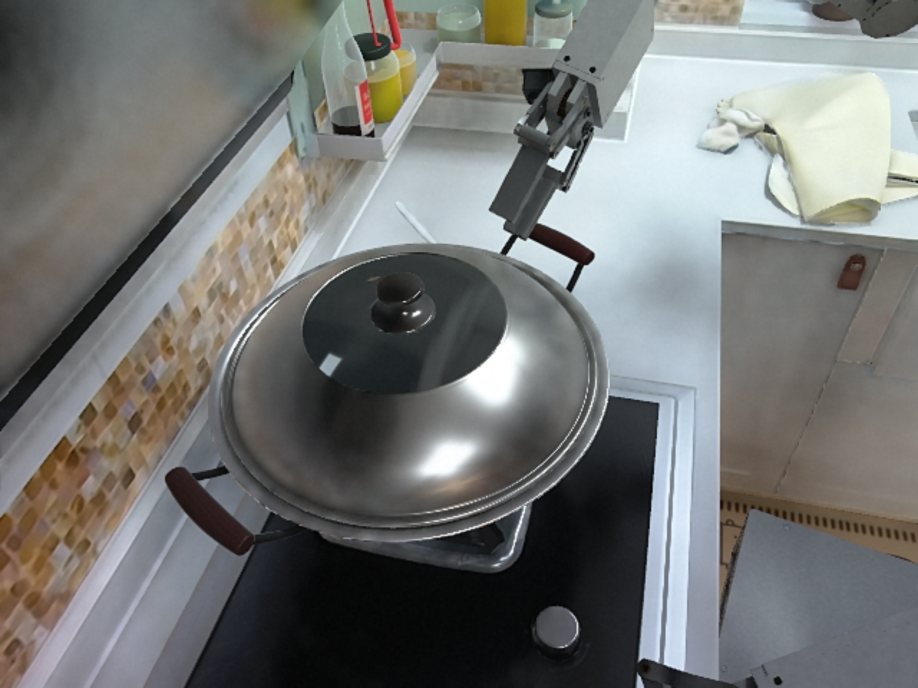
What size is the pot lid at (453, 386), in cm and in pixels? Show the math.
Real size ≈ 36.3 cm
Opposite edges: (222, 386), (598, 386)
Size in pixels = 598 − 222 = 376 px
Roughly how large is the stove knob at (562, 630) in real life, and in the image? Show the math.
Real size ≈ 4.1 cm
Opposite edges: (535, 630), (579, 630)
Size in pixels = 579 − 535 = 44 px
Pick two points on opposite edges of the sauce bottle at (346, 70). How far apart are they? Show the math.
Real size ≈ 5.7 cm
Opposite edges: (322, 75), (365, 68)
Size in pixels = √((365 − 322)² + (75 − 68)²) = 44 px
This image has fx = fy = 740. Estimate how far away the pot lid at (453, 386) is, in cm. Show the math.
Depth = focal length × real size ÷ size in pixels = 740 × 36.3 ÷ 376 = 71.4 cm
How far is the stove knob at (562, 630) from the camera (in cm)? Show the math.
Depth = focal length × real size ÷ size in pixels = 740 × 4.1 ÷ 44 = 69.0 cm
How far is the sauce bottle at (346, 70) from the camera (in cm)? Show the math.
Depth = focal length × real size ÷ size in pixels = 740 × 5.7 ÷ 44 = 95.9 cm
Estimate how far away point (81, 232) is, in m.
0.302
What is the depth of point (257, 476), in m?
0.650
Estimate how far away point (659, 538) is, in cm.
78.2
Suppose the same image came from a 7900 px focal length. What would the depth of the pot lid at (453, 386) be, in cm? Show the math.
Depth = focal length × real size ÷ size in pixels = 7900 × 36.3 ÷ 376 = 762.7 cm
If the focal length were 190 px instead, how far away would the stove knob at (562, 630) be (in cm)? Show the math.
Depth = focal length × real size ÷ size in pixels = 190 × 4.1 ÷ 44 = 17.7 cm
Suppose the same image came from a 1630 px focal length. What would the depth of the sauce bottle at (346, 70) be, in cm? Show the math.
Depth = focal length × real size ÷ size in pixels = 1630 × 5.7 ÷ 44 = 211.2 cm
